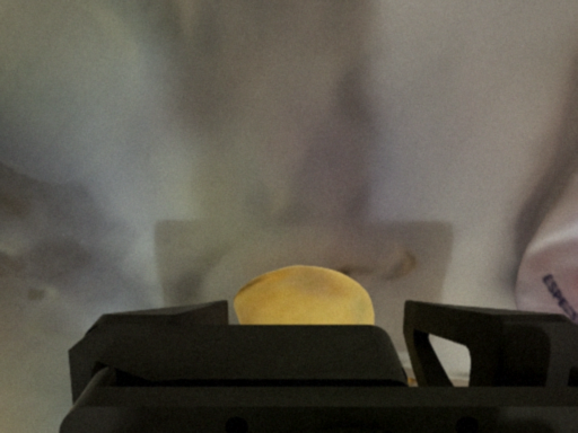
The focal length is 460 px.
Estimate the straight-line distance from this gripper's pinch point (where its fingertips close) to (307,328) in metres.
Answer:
0.083

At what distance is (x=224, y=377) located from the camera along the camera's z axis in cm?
9.1

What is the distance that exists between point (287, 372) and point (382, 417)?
0.020 meters

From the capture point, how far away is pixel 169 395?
0.082 m

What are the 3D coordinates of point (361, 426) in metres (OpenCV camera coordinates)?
(0.013, 0.037, 0.080)

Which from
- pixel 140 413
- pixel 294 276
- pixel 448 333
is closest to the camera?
pixel 140 413

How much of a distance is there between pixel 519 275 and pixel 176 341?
12.4 centimetres

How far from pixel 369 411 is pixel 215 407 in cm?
2.7

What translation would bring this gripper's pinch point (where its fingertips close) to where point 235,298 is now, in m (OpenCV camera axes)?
(-0.033, -0.006, 0.005)

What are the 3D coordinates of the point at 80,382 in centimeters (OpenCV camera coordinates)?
(-4.4, 3.5, 9.8)

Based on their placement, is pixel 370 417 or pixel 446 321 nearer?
pixel 370 417

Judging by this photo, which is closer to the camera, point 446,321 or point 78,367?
point 78,367

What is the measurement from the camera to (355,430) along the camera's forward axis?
0.079m

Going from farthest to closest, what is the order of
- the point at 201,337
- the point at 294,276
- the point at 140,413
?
the point at 294,276 > the point at 201,337 > the point at 140,413

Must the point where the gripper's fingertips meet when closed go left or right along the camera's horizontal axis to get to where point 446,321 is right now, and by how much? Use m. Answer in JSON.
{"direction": "right", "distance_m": 0.037}

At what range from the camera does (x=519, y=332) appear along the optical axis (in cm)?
10.7

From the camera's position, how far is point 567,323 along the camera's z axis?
107mm

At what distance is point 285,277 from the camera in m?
0.181

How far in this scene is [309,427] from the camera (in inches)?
3.14

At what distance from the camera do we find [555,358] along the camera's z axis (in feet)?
0.356

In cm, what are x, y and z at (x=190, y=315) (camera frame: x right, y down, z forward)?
(-2.7, 2.7, 12.4)

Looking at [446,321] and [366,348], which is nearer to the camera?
[366,348]

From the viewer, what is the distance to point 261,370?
0.300 ft

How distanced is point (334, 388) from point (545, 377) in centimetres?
5.9

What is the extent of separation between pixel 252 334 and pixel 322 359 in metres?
0.018

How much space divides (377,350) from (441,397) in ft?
0.053
